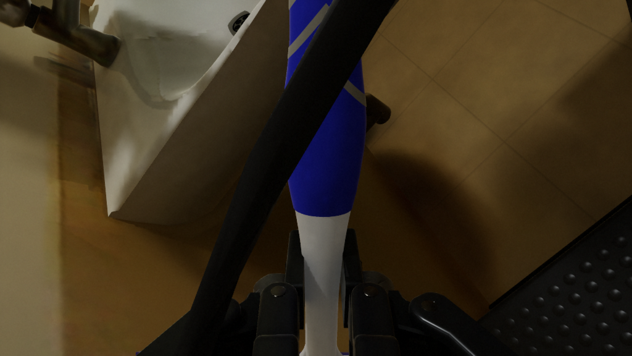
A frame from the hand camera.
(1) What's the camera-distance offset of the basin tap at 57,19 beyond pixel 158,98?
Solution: About 7.0 centimetres.
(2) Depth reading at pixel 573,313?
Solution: The camera is 41.0 centimetres from pixel 573,313.
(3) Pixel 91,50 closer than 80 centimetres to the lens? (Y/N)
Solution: Y
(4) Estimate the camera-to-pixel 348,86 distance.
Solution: 12.7 centimetres, roughly.
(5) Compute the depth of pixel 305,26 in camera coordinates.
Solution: The camera is 12.1 centimetres from pixel 305,26.
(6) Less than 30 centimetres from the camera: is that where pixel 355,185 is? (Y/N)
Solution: Y
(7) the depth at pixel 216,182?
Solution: Estimated at 41.9 centimetres.
